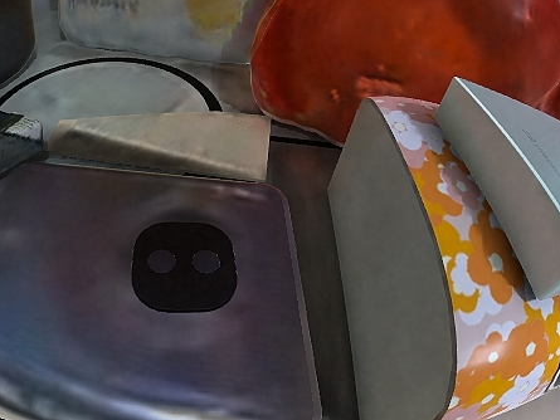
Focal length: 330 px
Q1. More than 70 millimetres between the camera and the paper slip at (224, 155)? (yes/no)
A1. Yes.

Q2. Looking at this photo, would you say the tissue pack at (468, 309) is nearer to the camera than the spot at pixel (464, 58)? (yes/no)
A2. Yes.

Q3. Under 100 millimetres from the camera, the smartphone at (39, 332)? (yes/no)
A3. Yes.

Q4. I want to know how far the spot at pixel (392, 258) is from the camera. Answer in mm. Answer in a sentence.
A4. The z-distance from the camera to the spot at pixel (392, 258) is 71 millimetres.

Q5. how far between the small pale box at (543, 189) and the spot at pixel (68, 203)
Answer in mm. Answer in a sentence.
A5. From the small pale box at (543, 189) to the spot at pixel (68, 203) it is 113 millimetres.

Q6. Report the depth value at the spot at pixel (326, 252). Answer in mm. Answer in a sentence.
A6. The camera is separated from the spot at pixel (326, 252) by 108 millimetres.

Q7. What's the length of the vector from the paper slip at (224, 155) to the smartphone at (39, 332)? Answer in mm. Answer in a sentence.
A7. distance from the paper slip at (224, 155) to the smartphone at (39, 332) is roughly 87 millimetres

